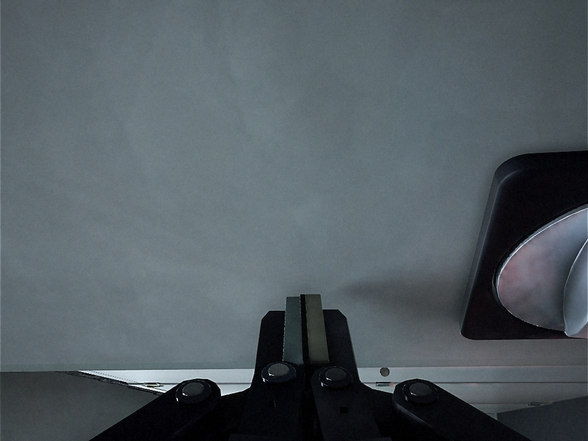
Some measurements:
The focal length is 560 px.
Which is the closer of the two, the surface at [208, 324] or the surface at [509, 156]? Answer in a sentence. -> Comparing the surface at [208, 324] and the surface at [509, 156], the smaller distance from the camera belongs to the surface at [509, 156].
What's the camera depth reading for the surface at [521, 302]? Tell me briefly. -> The camera depth at the surface at [521, 302] is 17.1cm.
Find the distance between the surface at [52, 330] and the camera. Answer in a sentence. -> The estimated depth of the surface at [52, 330] from the camera is 20.6cm.
